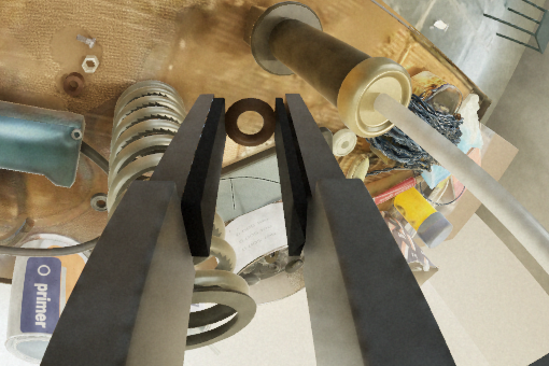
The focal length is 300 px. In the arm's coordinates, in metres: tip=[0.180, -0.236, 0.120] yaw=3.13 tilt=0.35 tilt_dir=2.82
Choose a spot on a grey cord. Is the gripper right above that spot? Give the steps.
Grey cord: at (46, 252)
Going straight down, the gripper lands at: (179, 13)
Gap right in the image ≈ -0.166 m
Gap up in the image ≈ -0.164 m
Image right, in the arm's axes = (cos(yaw), sin(yaw)) = (cos(3.13), sin(3.13)) = (-1.000, 0.012)
Image up, in the arm's axes = (-sin(yaw), cos(yaw)) = (-0.012, -1.000)
Move = gap right * image right + gap up * image up = -0.166 * (-1.000, 0.012) + (-0.164) * (-0.012, -1.000) = (0.168, 0.162) m
New position = tip + move = (0.180, -0.236) + (0.168, 0.162) = (0.348, -0.074) m
Distance to move = sqrt(0.168^2 + 0.162^2) = 0.233 m
Lined up (within 0.02 m)? 0.233 >= 0.02, so no
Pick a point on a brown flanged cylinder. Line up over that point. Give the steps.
Brown flanged cylinder: at (298, 45)
Going straight down, the gripper lands at: (179, 13)
Gap right in the image ≈ 0.060 m
Gap up in the image ≈ -0.009 m
Image right, in the arm's axes = (cos(yaw), sin(yaw)) = (cos(3.13), sin(3.13)) = (-1.000, 0.012)
Image up, in the arm's axes = (-sin(yaw), cos(yaw)) = (-0.012, -1.000)
Move = gap right * image right + gap up * image up = 0.060 * (-1.000, 0.012) + (-0.009) * (-0.012, -1.000) = (-0.060, 0.010) m
New position = tip + move = (0.180, -0.236) + (-0.060, 0.010) = (0.120, -0.226) m
Distance to move = sqrt((-0.060)^2 + 0.010^2) = 0.061 m
Already lined up (within 0.02 m)? 0.061 >= 0.02, so no
